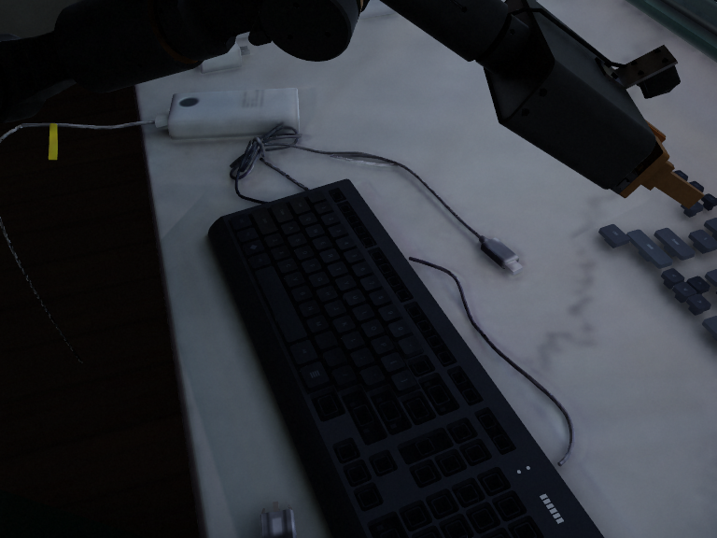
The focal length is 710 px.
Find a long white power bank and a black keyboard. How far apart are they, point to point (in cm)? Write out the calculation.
Long white power bank: pixel (188, 120), depth ≈ 80.2 cm
Black keyboard: pixel (435, 479), depth ≈ 47.9 cm
Gap across the image ≈ 39.2 cm
Depth gap = 80.2 - 47.9 = 32.3 cm
Distance = √(gap across the image² + depth gap²) = √(39.2² + 32.3²) = 50.8 cm
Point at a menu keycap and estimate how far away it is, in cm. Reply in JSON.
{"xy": [312, 377], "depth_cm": 53.8}
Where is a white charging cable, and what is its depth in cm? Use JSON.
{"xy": [161, 121], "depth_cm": 83.3}
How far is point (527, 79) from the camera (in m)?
0.427
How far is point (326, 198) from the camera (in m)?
0.703
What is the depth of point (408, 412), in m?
0.523
